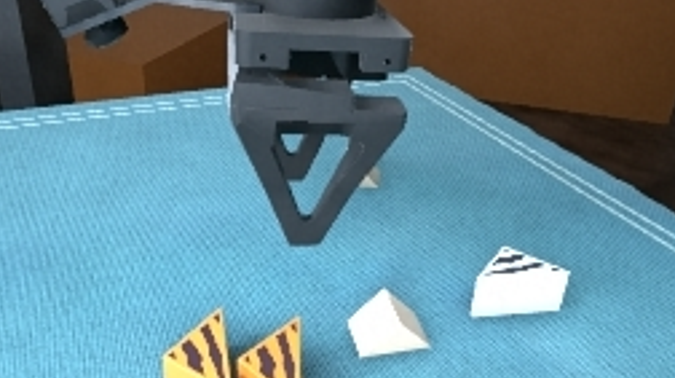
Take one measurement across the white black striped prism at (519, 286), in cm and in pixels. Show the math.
Actual span ≈ 3.6 cm
Endpoints: (519, 252), (519, 313)
Span in pixels = 313 - 252 = 61 px
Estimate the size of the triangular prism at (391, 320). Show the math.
Actual span ≈ 3.9 cm
Endpoints: (349, 327), (417, 317)
Span in pixels = sqrt((417 - 349)^2 + (327 - 317)^2) = 69 px
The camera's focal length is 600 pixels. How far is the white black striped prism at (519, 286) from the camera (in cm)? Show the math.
Depth = focal length * actual span / span in pixels = 600 * 3.6 / 61 = 35.4 cm
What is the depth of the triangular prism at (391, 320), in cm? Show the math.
Depth = focal length * actual span / span in pixels = 600 * 3.9 / 69 = 33.9 cm
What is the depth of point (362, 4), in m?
0.24
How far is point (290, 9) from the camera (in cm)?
22.9
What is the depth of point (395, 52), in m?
0.22
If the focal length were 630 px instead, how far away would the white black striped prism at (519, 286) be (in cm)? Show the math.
Depth = focal length * actual span / span in pixels = 630 * 3.6 / 61 = 37.2 cm
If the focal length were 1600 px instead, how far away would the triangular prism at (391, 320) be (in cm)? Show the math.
Depth = focal length * actual span / span in pixels = 1600 * 3.9 / 69 = 90.4 cm
